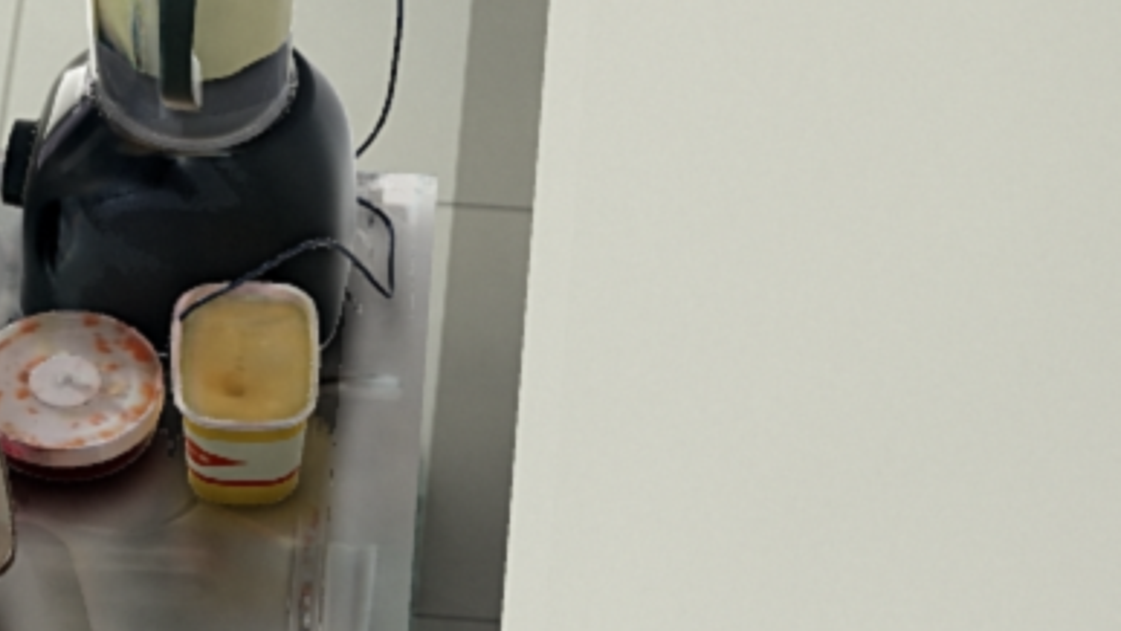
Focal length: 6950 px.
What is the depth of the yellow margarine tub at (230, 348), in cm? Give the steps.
True span ≈ 8.6 cm
Edges: (174, 393), (315, 393)
Span in pixels = 315 - 174 = 141 px
Depth = focal length * true span / span in pixels = 6950 * 8.6 / 141 = 423.9 cm
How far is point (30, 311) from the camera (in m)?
4.38
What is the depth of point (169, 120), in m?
4.26
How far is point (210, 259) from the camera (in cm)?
431.1
